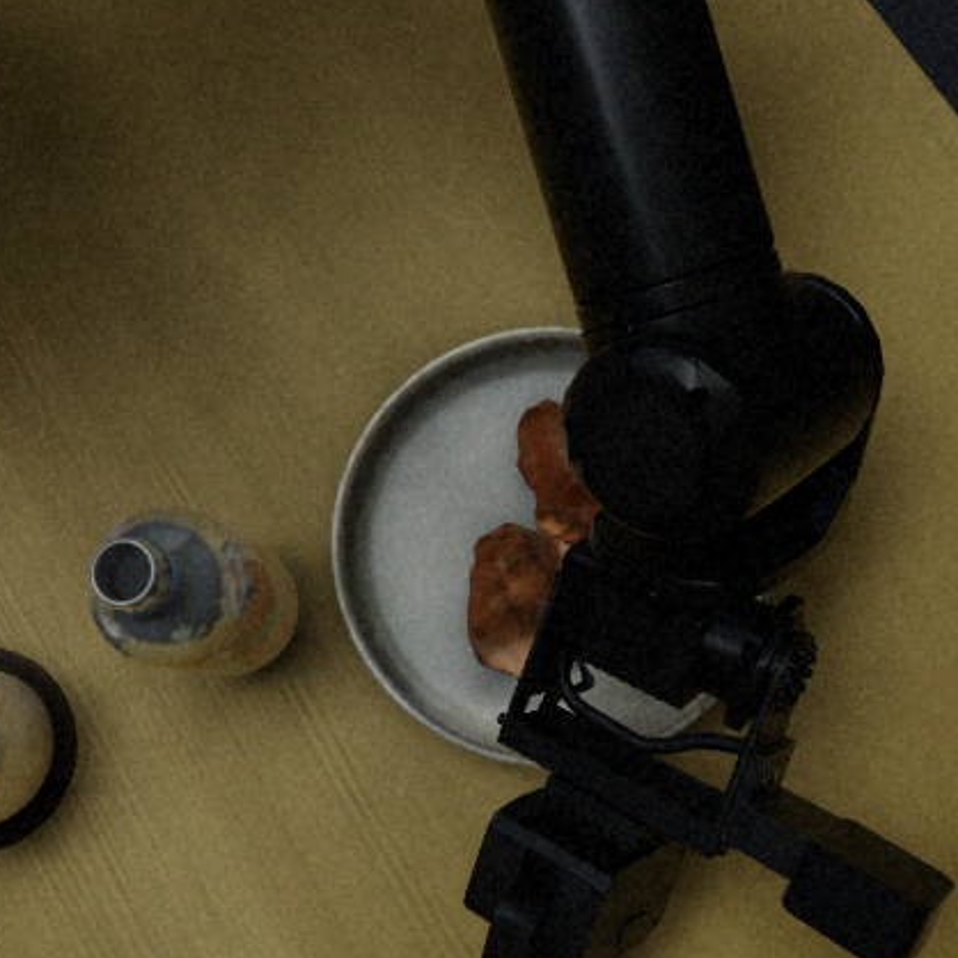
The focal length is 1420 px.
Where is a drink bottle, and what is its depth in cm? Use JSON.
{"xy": [189, 592], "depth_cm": 55.0}
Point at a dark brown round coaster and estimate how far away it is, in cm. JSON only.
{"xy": [65, 766], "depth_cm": 69.8}
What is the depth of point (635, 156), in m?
0.47
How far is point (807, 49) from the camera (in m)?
0.74
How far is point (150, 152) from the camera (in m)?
0.76
